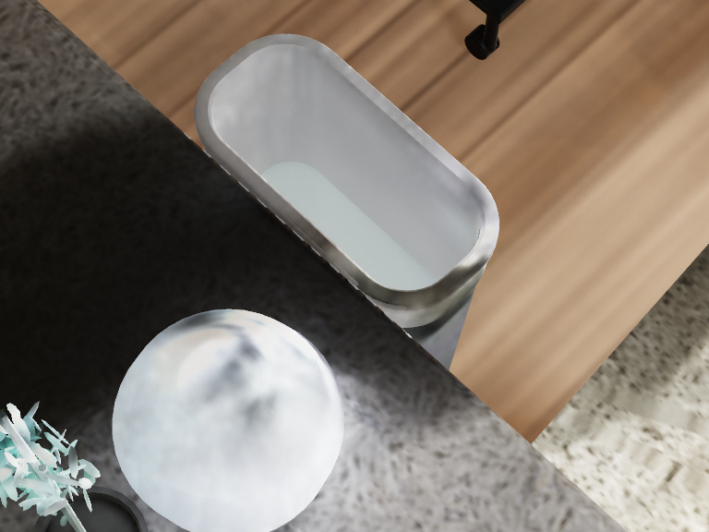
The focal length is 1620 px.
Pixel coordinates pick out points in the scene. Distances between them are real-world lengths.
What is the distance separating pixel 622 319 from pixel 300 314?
1150mm

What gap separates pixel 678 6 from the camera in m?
2.640

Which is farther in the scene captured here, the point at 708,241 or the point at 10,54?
the point at 708,241

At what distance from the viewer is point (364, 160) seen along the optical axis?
5.808 feet

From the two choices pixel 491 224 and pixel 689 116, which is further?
pixel 689 116

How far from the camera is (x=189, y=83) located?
101.61 inches

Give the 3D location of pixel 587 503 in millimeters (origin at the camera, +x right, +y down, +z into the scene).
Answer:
(187, 190, 1295)

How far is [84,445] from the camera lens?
1.313 metres

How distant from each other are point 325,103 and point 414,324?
0.907 feet

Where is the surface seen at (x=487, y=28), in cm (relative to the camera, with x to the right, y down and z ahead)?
(20.7, -36.9, 251.1)

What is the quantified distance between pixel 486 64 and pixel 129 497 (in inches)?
57.09

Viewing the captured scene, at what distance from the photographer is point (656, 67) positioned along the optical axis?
2.594 meters

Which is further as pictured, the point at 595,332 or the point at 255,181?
the point at 595,332

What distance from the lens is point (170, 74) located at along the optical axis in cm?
258.8

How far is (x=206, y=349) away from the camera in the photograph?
46.38 inches

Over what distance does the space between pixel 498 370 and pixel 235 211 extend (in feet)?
3.465

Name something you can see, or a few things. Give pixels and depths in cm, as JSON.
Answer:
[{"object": "plant", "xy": [79, 502], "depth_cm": 124.0}]

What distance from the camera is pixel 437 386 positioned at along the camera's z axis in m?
1.334
